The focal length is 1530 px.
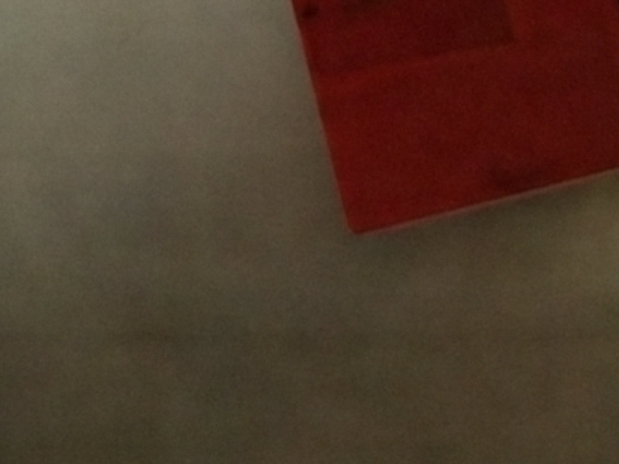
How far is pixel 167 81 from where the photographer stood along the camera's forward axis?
0.950 ft

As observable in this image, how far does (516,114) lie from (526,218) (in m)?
0.052

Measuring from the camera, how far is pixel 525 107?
0.233 meters

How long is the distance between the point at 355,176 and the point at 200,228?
6.0cm

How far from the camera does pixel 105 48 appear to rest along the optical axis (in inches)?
11.45

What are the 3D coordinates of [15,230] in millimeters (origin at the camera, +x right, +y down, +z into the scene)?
(-54, 0, 293)

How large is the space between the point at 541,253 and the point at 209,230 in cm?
6.2

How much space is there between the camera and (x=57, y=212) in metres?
0.292

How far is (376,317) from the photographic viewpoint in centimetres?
28.5

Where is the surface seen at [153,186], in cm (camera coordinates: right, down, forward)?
(-2.9, -0.8, 29.0)

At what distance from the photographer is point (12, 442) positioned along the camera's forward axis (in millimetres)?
293

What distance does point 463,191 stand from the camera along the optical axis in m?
0.234

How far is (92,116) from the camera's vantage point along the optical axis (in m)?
0.291

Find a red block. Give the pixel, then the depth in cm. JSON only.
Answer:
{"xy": [419, 26], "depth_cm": 23.5}
